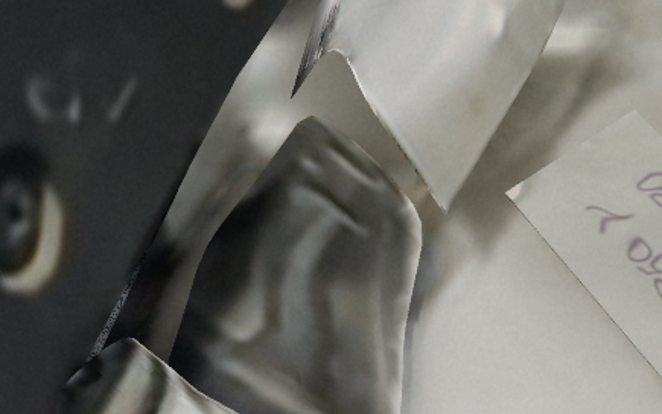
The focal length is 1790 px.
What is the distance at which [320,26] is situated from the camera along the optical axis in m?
0.227

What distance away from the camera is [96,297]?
173 millimetres

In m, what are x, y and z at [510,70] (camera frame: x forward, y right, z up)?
(0.224, 0.023, 0.017)

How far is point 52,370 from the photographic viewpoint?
166 mm

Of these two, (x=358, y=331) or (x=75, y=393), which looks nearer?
(x=75, y=393)

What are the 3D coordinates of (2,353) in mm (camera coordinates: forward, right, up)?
(157, -29, -13)

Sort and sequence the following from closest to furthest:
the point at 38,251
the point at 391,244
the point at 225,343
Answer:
the point at 38,251
the point at 225,343
the point at 391,244

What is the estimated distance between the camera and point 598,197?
0.767 ft

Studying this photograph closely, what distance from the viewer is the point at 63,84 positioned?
0.167 meters

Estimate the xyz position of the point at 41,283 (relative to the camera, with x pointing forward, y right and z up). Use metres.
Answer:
(0.164, -0.026, -0.007)

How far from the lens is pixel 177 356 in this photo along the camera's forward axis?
0.656ft

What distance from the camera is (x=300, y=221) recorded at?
209mm

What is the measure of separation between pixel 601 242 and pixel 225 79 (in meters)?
0.059

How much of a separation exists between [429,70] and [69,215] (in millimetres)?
60

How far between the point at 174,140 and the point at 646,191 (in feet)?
0.242

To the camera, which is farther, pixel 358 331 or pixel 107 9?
pixel 358 331

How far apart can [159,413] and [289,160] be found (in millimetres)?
53

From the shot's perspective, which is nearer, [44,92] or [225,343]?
[44,92]

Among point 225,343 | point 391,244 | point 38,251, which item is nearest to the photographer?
point 38,251

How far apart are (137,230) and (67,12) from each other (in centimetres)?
2.4

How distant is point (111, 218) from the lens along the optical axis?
0.175m

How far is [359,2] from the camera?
0.216 m
